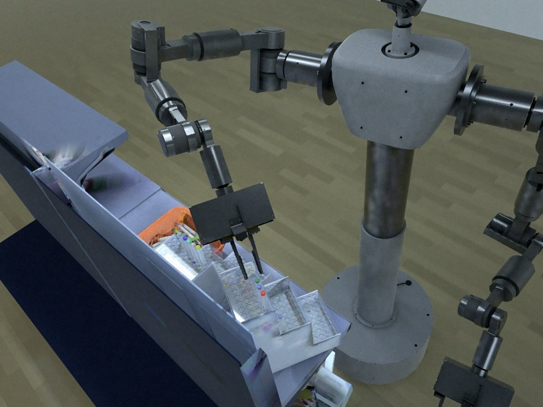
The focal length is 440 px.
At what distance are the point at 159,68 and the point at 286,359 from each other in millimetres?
806

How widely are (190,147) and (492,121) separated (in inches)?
28.00

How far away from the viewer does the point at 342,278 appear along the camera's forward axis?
2143mm

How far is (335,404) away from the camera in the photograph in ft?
5.025

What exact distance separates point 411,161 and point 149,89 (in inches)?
30.21

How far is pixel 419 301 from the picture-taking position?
6.596 feet

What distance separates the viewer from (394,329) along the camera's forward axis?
1.932 meters

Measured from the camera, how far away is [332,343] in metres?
1.179

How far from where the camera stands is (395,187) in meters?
1.354

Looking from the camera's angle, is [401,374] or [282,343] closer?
[282,343]

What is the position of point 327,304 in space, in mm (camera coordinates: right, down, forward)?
(262, 469, 2055)

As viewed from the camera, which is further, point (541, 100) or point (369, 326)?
point (369, 326)

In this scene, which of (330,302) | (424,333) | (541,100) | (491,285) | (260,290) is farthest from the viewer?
(330,302)

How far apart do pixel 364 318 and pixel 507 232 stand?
0.849 m

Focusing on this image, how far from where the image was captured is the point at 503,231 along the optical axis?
4.205 feet

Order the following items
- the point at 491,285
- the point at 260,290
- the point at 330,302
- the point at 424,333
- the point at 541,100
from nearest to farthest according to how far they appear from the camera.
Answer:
the point at 260,290 < the point at 541,100 < the point at 491,285 < the point at 424,333 < the point at 330,302

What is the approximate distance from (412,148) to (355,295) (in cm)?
106.2

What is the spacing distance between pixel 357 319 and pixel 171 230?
960 mm

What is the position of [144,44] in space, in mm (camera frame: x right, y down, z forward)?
(-300, -377, 1048)

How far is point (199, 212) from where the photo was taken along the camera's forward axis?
0.919 m

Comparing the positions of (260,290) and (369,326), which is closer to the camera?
(260,290)

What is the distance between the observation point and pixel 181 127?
90.7 cm

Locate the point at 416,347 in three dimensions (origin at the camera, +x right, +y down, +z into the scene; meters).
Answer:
(0.611, 0.609, 1.866)
